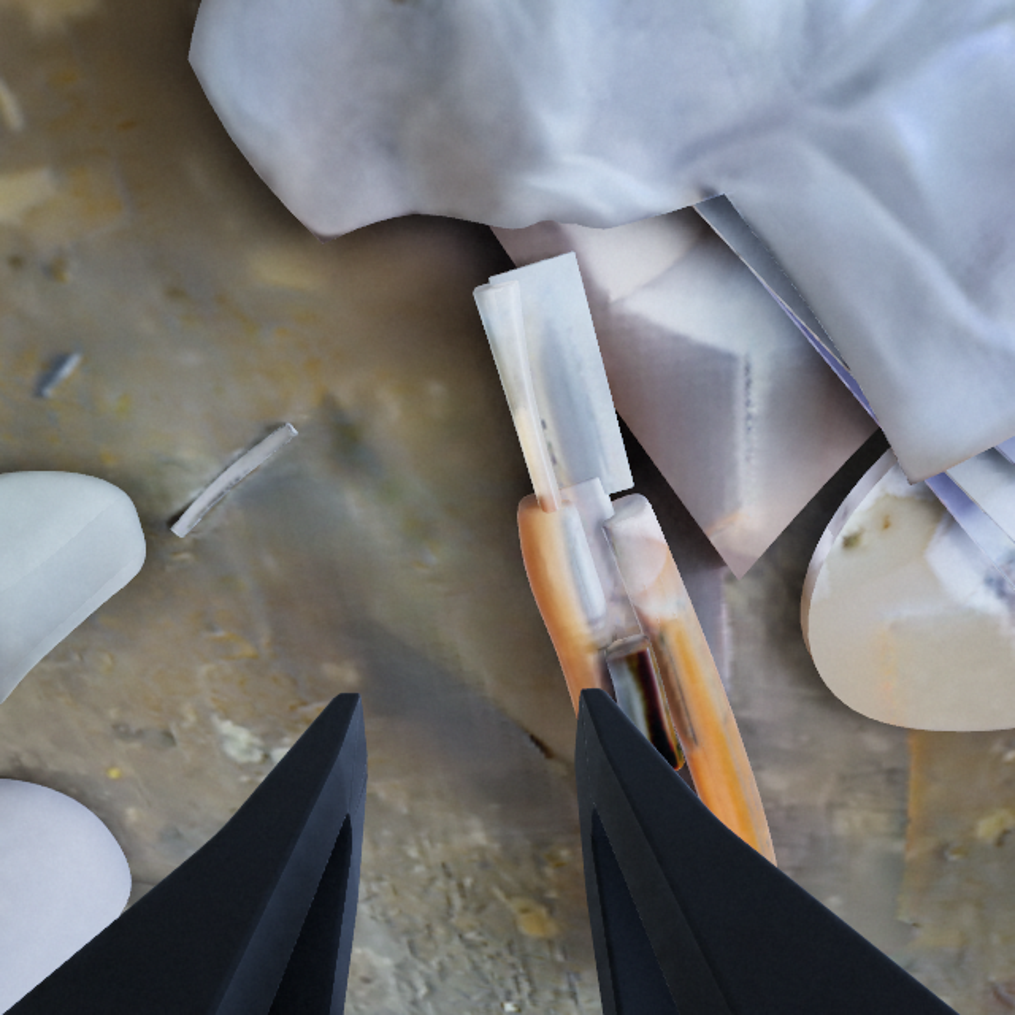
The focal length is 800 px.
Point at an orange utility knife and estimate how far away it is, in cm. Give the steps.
Location: (603, 636)
Edges: (537, 604), (672, 557)
Size in pixels = sqrt((672 - 537)^2 + (604 - 557)^2) = 143 px
True size ≈ 2.9 cm
Distance = focal length * true size / size in pixels = 800 * 2.9 / 143 = 16.2 cm
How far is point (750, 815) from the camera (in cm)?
17.8
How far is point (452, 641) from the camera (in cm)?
18.6
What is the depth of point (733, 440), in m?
0.16
